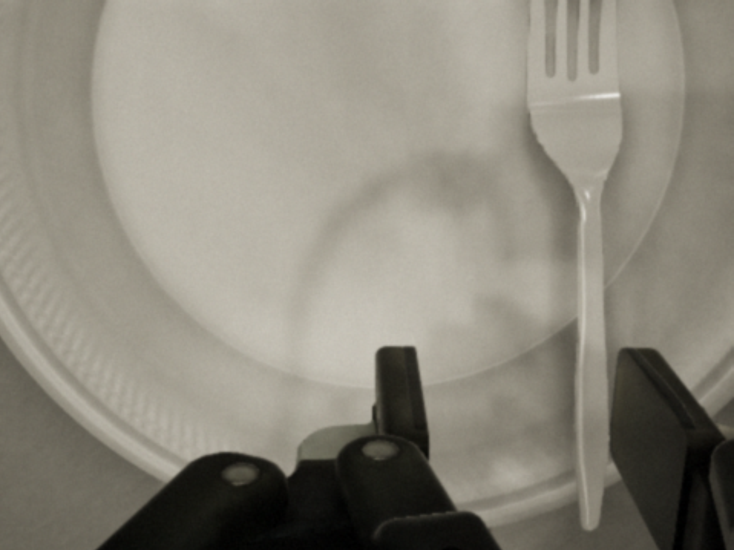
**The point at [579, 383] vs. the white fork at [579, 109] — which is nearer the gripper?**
the point at [579, 383]

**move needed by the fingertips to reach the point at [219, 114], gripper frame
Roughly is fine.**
3 inches to the left / 1 inch up / 4 inches forward

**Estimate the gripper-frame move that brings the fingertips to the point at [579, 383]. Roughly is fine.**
1 inch to the right / 1 inch down / 2 inches forward

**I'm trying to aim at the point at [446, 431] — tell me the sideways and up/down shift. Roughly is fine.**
0 inches to the left / 2 inches down

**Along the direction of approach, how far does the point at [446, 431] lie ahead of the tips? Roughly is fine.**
~3 inches

